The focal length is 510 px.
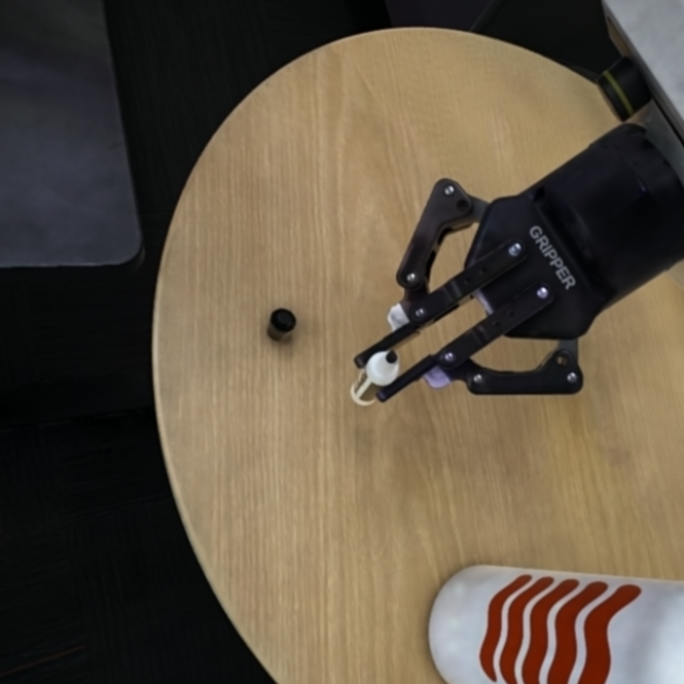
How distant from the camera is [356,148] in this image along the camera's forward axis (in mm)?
471

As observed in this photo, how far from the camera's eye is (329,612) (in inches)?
12.92

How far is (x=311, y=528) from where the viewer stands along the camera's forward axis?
1.130ft

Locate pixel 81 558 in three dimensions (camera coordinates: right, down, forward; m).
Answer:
(-0.430, 0.369, 0.889)

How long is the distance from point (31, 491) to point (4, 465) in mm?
60

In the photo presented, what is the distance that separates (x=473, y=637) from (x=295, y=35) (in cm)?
153.6

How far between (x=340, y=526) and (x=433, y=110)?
1.337ft

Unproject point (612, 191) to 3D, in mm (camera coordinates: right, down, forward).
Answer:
(121, -66, 218)

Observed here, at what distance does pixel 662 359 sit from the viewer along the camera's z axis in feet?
1.671

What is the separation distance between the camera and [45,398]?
2.956 ft

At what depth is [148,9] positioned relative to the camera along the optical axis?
52.29 inches

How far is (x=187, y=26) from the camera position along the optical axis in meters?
1.348

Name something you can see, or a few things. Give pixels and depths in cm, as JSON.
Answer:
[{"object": "white marker", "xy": [382, 372], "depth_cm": 25.6}, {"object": "white water bottle", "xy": [618, 671], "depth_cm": 18.6}]

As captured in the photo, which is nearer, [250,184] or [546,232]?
[546,232]

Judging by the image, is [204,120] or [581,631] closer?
[581,631]

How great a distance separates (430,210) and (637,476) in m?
0.359

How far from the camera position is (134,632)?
0.868 m

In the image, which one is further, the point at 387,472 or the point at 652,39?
the point at 387,472
